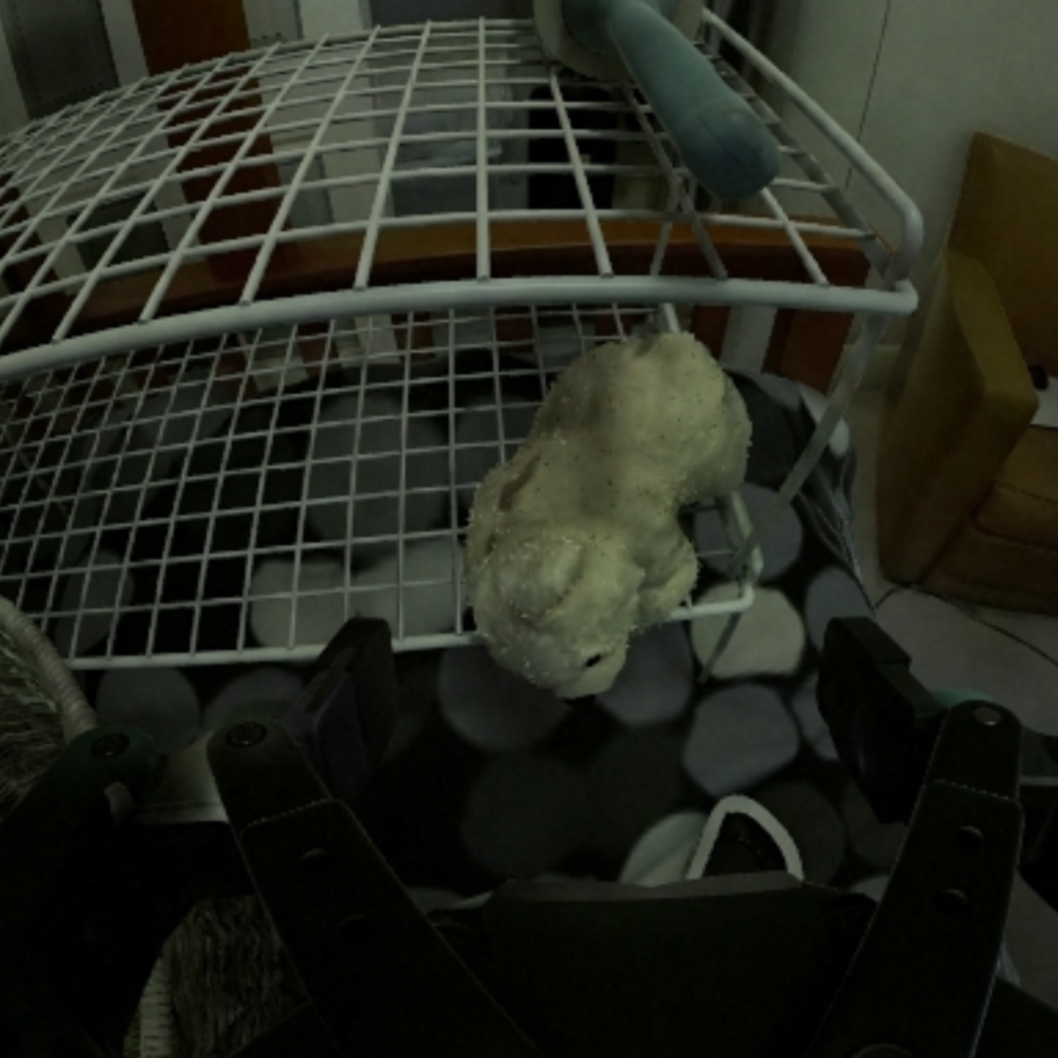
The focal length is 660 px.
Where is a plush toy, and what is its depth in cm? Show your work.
Position in the image: (673, 411)
Opposite edges: (521, 446), (696, 570)
Size in pixels = sqrt((696 - 521)^2 + (570 - 446)^2) = 214 px
Physical size ≈ 9.2 cm
Distance = focal length * physical size / size in pixels = 660 * 9.2 / 214 = 28.4 cm
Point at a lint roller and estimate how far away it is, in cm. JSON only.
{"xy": [577, 31], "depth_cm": 18.7}
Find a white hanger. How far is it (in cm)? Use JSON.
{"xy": [703, 844], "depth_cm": 36.0}
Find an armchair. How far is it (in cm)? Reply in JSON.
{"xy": [1009, 304], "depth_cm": 131.1}
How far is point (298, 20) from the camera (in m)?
0.884
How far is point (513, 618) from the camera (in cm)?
22.9
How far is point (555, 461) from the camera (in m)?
0.254
